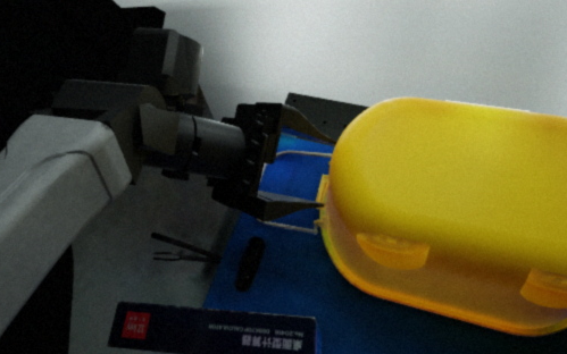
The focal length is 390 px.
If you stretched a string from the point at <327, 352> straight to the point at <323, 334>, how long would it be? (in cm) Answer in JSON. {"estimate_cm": 1.8}
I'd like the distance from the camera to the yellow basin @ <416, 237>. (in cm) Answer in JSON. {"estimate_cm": 34.6}
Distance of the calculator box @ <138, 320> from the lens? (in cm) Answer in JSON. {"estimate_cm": 33.9}
